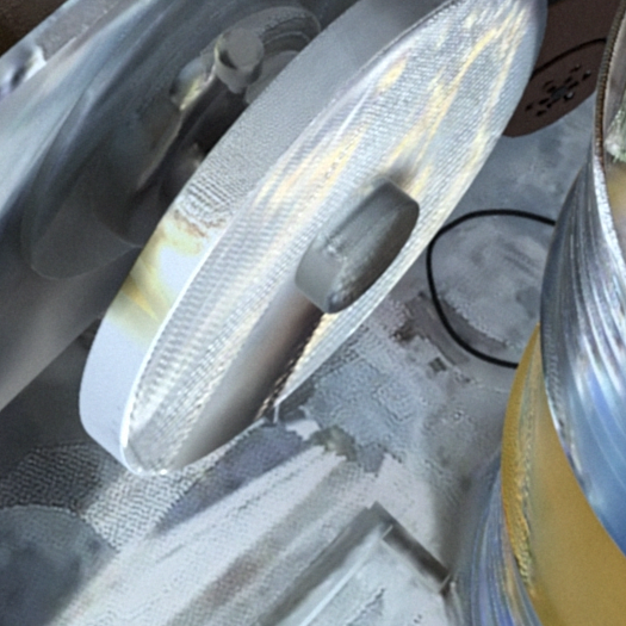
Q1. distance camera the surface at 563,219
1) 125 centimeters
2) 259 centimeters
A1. 2) 259 centimeters

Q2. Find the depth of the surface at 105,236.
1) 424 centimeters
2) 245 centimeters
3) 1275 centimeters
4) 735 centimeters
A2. 2) 245 centimeters

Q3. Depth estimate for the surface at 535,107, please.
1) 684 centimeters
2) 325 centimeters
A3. 2) 325 centimeters

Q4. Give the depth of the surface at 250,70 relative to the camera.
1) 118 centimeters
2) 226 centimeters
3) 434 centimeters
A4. 2) 226 centimeters

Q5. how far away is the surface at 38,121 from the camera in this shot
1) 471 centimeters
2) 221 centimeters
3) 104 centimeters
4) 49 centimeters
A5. 2) 221 centimeters

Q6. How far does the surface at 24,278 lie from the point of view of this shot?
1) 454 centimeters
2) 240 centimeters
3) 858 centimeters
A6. 2) 240 centimeters

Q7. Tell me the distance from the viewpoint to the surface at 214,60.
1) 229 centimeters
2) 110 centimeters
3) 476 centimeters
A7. 1) 229 centimeters

